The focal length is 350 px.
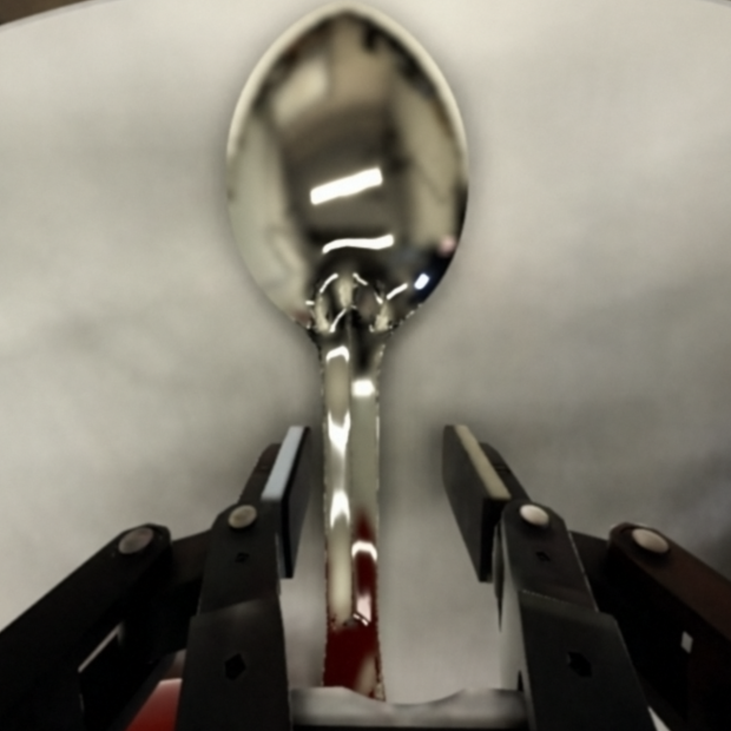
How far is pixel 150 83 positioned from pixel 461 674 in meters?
0.252

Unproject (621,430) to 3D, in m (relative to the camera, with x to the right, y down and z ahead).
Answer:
(0.095, 0.019, 0.141)

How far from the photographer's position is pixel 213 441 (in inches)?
5.30

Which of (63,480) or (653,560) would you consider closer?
(653,560)

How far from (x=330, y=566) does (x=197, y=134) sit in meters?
0.155

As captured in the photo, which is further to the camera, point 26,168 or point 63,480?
point 63,480

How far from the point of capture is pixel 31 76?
3.45 inches

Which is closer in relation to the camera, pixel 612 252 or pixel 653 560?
pixel 653 560

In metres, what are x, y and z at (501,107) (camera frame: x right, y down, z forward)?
(0.042, -0.084, 0.097)

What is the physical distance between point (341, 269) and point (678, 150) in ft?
0.387

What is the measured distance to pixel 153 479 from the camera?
5.48 inches

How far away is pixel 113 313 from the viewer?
0.116 meters

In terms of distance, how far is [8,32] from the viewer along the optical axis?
0.083 m

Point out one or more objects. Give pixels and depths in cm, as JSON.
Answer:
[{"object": "large steel serving spoon", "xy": [359, 140], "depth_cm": 7.9}]

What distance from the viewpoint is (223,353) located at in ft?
0.402

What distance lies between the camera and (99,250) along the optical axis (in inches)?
4.24

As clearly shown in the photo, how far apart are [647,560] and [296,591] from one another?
12.9 cm

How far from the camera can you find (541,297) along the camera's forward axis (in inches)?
4.75
